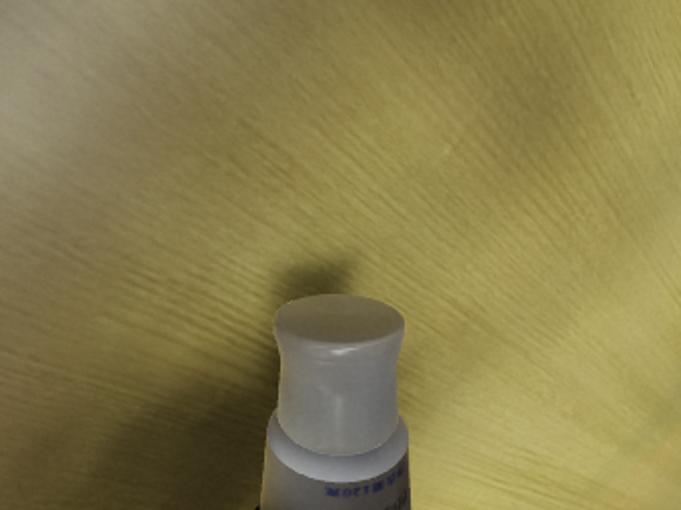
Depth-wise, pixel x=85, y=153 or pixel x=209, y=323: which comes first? Of pixel x=85, y=153 and pixel x=209, y=323, nearest the camera position is pixel x=85, y=153.
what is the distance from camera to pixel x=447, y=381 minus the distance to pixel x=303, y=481 From the camera, pixel x=447, y=381 is more distant than pixel x=303, y=481 by 4.7 inches.
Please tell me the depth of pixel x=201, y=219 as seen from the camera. Pixel x=201, y=219 sits 4.8 inches from the camera.
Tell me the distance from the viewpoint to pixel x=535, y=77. Looking through the camera, pixel x=535, y=77 is about 5.8 inches away.
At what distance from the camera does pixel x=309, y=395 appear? The camera is separated from pixel x=309, y=395 by 3.5 inches.
